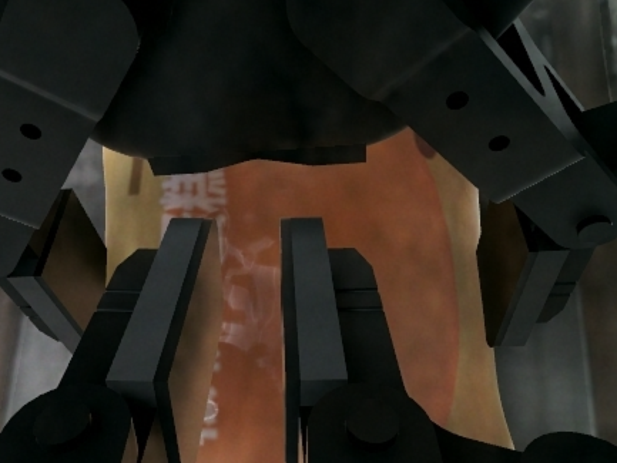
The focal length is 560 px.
The surface at (526, 389) from the surface at (181, 341), distance? 10.3 cm
what's the real distance the surface at (107, 90) to the surface at (325, 432) 4.1 cm
What is the distance between the camera and the surface at (181, 341)? 6.5 cm
Quick one: depth of the surface at (428, 288)? 11.7 cm
quick q: the surface at (526, 389) under 30 cm from the cam? Answer yes or no. Yes
How far is the surface at (160, 201) from me, looking through this camera? 12.3 cm
